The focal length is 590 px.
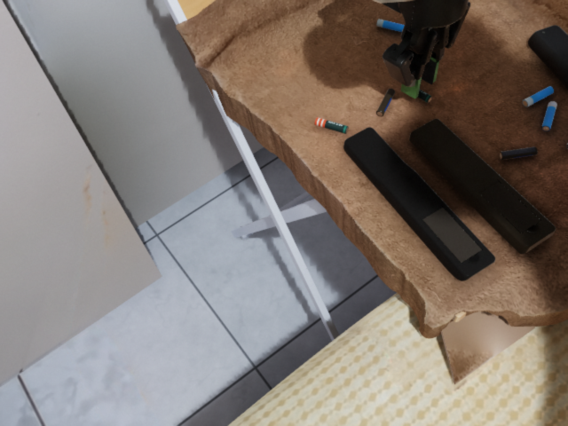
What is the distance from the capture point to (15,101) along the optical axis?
0.936 metres

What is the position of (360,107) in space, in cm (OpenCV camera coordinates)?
(10.1, -13.9, 77.4)

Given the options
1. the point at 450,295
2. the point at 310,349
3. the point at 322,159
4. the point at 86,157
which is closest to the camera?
the point at 450,295

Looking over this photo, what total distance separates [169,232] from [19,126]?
662 millimetres

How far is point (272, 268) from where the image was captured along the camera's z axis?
1511mm

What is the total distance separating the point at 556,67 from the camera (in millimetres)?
770

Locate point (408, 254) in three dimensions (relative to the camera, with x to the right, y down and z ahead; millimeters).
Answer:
(140, 46, 658)

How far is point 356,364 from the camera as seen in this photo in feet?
2.219

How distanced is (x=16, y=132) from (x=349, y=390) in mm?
691

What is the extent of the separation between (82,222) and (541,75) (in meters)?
0.889

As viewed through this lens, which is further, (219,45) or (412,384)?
(219,45)

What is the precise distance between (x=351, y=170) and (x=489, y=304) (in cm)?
22.5

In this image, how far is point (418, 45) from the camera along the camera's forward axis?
66.4 cm

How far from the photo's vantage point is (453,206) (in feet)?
2.252

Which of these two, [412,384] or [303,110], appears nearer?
[412,384]

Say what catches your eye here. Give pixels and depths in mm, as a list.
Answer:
- blue battery (553, 105): 742 mm
- remote control (461, 168): 692 mm
- black tv remote (389, 173): 695 mm

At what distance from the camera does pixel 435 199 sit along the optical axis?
667 mm

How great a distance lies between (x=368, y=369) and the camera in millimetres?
671
